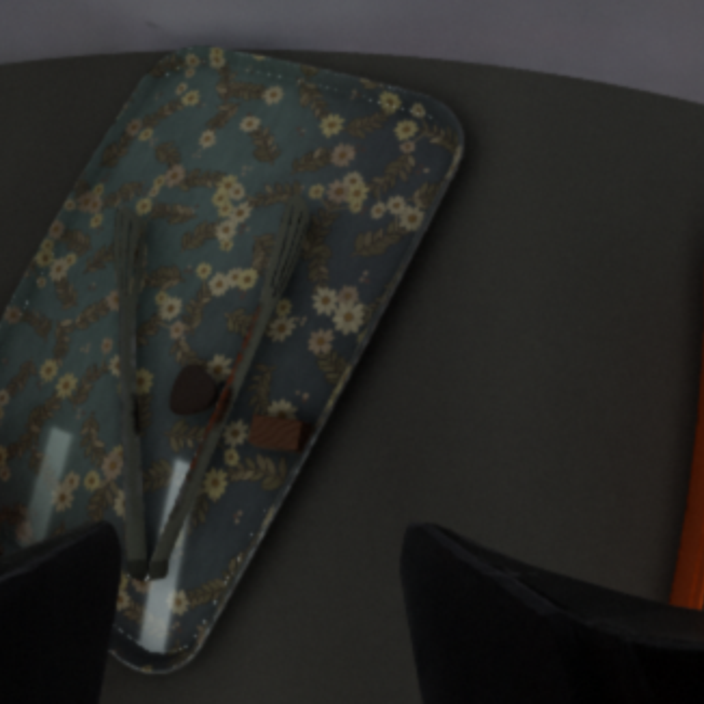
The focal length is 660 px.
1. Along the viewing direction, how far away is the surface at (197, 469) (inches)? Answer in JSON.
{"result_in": 15.7}
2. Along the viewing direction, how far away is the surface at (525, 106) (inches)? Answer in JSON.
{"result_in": 17.4}
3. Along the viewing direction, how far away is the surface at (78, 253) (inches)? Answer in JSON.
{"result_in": 19.6}
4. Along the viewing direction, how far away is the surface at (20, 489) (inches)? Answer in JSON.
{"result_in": 17.8}
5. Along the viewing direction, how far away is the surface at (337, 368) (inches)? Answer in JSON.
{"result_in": 16.4}
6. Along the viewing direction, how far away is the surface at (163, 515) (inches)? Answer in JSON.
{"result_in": 16.5}
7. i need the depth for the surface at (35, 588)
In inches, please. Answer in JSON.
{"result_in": 2.7}
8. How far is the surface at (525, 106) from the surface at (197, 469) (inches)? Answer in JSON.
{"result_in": 13.4}
